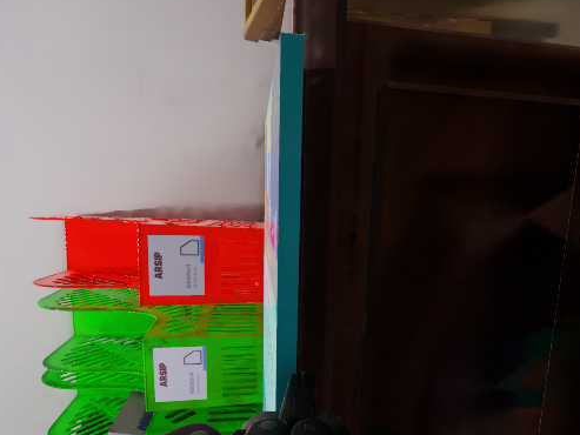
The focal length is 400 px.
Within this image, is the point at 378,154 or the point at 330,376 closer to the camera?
the point at 330,376

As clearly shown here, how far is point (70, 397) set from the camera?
0.659 metres

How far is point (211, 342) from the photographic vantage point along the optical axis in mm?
419

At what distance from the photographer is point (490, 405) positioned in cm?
24.4

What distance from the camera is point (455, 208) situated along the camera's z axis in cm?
23.3

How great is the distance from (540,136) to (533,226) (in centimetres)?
5.4

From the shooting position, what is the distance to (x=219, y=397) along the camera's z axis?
0.423 meters

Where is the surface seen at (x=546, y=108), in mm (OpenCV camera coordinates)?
(155, -65, 234)

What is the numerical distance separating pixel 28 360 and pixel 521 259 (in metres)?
0.717

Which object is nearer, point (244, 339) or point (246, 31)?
point (244, 339)

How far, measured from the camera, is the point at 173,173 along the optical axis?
2.140ft

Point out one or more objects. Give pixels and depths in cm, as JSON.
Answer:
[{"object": "green basket", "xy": [87, 385], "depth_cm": 51.7}, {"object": "textbook", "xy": [287, 140], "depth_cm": 14.8}, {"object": "red basket", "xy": [150, 256], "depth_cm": 40.7}]

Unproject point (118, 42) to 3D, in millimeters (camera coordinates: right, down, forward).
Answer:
(-237, -242, 637)

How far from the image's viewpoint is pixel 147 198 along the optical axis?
651 mm

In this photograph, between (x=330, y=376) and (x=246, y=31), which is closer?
(x=330, y=376)

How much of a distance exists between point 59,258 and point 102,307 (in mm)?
177

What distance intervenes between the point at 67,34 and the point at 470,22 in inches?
22.40

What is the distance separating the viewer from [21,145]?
63.5 centimetres
